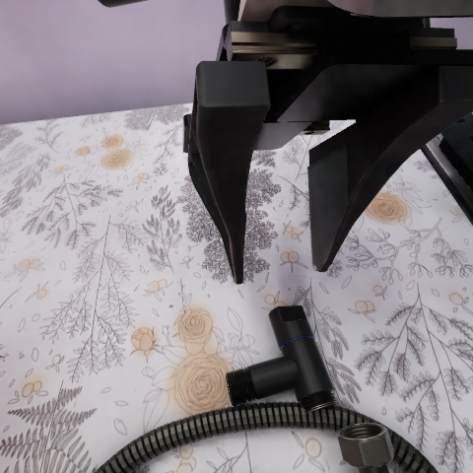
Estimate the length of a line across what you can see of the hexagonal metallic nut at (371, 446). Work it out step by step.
Physical size ≈ 2.5 cm
Edge pixels: (342, 455), (391, 441)
Size in the image = √((391 - 342)² + (455 - 441)²) = 51 px
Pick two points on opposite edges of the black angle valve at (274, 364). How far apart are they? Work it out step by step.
Physical size ≈ 6.2 cm
Edge pixels: (225, 378), (320, 352)
Size in the image = √((320 - 225)² + (378 - 352)²) = 98 px
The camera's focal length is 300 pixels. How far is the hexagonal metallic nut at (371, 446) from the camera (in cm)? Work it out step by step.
Distance from the camera = focal length · physical size / size in the image = 300 · 2.5 / 51 = 14.7 cm
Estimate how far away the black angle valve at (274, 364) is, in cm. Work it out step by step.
Distance from the camera = focal length · physical size / size in the image = 300 · 6.2 / 98 = 19.0 cm
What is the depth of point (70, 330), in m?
0.24
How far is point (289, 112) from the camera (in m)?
0.13
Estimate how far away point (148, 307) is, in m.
0.24
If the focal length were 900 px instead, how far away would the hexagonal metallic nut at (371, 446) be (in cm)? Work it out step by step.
Distance from the camera = focal length · physical size / size in the image = 900 · 2.5 / 51 = 44.1 cm
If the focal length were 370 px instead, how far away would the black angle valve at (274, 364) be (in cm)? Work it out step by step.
Distance from the camera = focal length · physical size / size in the image = 370 · 6.2 / 98 = 23.4 cm
